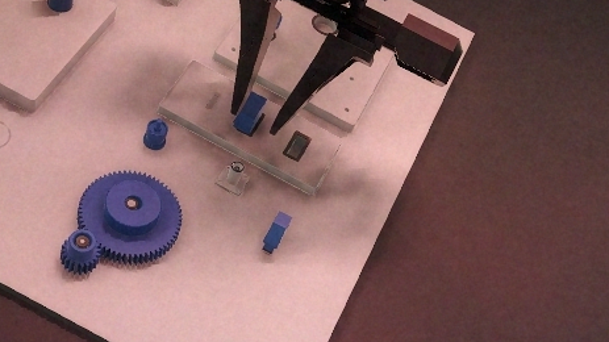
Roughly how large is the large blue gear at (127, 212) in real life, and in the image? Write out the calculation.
True size ≈ 6.3 cm
Edges: (98, 178), (163, 255)
Size in the image = √((163 − 98)² + (255 − 178)²) = 101 px
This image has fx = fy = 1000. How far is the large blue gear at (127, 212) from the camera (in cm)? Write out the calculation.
Distance from the camera = focal length × true size ÷ size in the image = 1000 × 6.3 ÷ 101 = 62.4 cm
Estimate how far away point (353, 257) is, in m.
0.64
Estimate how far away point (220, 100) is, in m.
0.67
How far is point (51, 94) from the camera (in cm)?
64.7
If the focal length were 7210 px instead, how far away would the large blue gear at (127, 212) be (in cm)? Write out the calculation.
Distance from the camera = focal length × true size ÷ size in the image = 7210 × 6.3 ÷ 101 = 449.7 cm
